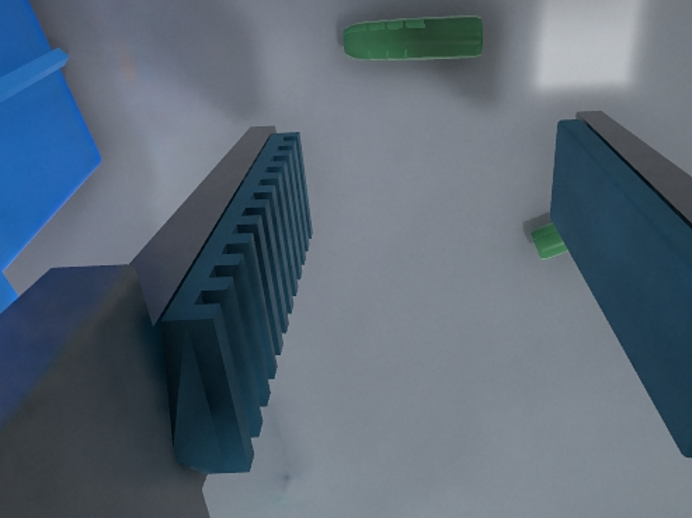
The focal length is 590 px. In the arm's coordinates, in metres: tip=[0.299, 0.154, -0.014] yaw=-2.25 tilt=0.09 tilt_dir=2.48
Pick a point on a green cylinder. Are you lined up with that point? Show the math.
Green cylinder: at (402, 35)
Going straight down, the gripper lands at: (418, 106)
Gap right in the picture: about -0.003 m
Gap up in the picture: about 0.015 m
Picture right, in the arm's axes = (cos(yaw), sin(yaw)) = (cos(-2.25), sin(-2.25)) = (-0.628, -0.778)
Picture up, in the arm's axes = (-sin(yaw), cos(yaw)) = (0.778, -0.628)
Move = gap right * picture right + gap up * picture up = -0.003 * (-0.628, -0.778) + 0.015 * (0.778, -0.628) = (0.014, -0.007) m
Target = tip + move = (0.299, 0.154) + (0.014, -0.007) = (0.313, 0.147) m
Distance to move = sqrt(0.014^2 + (-0.007)^2) = 0.016 m
Lined up (within 0.02 m)? 0.016 < 0.02, so yes
